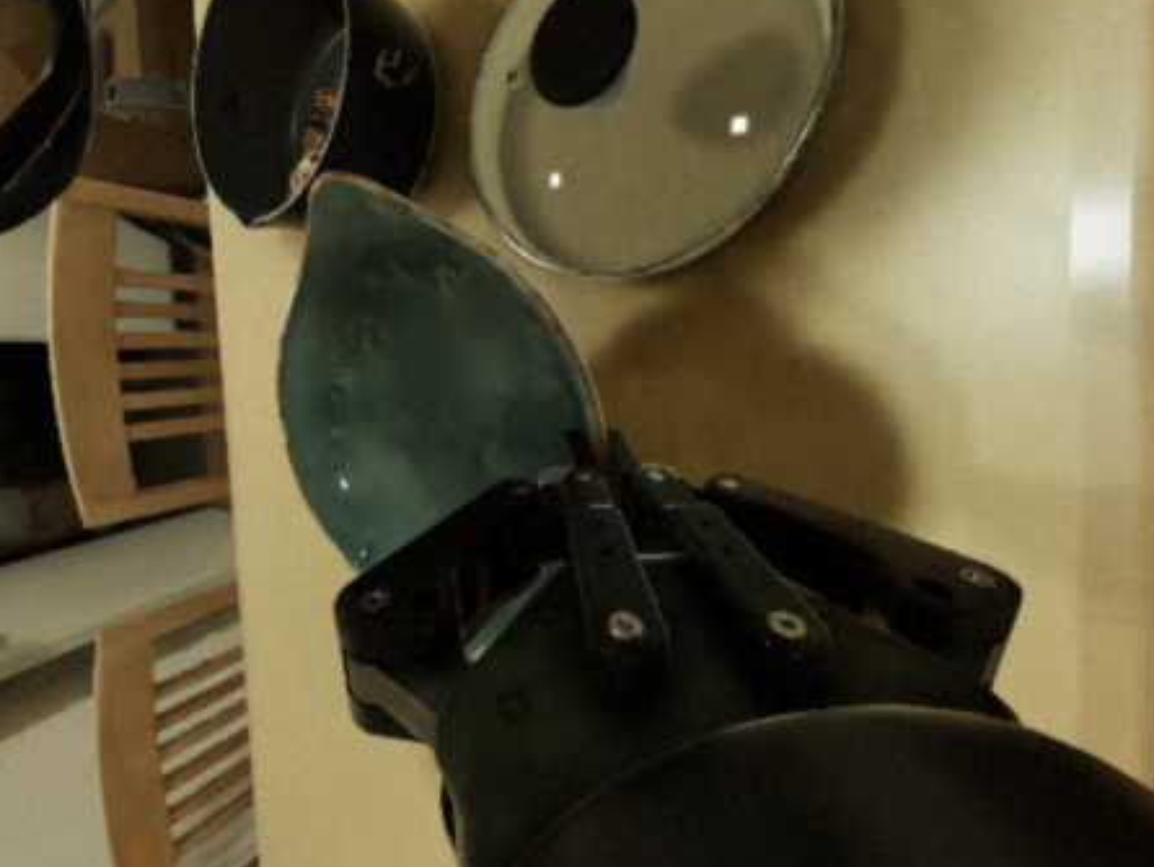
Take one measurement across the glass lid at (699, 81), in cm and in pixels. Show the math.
True size ~ 19.8 cm
Opposite edges: (476, 81), (832, 81)
Apparent size = 832 - 476 = 356 px
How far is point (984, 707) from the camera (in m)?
0.062
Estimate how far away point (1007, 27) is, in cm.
18.7
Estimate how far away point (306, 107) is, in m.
0.433
